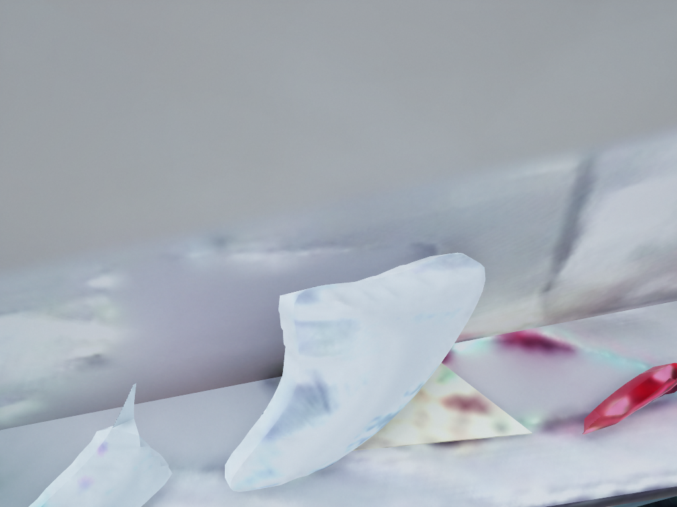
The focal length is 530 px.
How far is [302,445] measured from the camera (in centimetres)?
36.8

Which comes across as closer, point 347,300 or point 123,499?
point 347,300

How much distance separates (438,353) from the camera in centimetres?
37.8

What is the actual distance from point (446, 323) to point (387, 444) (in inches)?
4.89

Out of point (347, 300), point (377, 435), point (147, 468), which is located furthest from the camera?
point (377, 435)

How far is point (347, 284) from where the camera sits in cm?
32.9

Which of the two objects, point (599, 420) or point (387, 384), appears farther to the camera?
point (599, 420)

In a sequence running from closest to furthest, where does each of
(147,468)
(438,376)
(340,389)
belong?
(340,389)
(147,468)
(438,376)

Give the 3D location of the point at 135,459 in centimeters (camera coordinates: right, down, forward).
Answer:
(-14.2, 14.4, 37.3)

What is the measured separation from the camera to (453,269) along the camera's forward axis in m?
0.363

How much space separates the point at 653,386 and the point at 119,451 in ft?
1.277

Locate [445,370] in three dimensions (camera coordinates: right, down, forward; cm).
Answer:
(9.2, 10.1, 46.0)

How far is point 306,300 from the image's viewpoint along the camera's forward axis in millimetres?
314

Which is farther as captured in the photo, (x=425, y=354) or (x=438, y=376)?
(x=438, y=376)

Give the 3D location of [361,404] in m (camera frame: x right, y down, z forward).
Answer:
(0.016, 0.104, 0.367)

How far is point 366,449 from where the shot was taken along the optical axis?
42.2 centimetres

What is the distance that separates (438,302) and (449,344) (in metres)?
0.048

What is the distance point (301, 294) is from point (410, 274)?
0.081 meters

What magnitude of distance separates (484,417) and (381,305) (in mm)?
166

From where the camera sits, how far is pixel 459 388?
44.6cm

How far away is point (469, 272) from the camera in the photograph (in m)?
0.364

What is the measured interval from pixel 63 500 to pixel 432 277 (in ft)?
0.983

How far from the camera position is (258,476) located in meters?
0.374
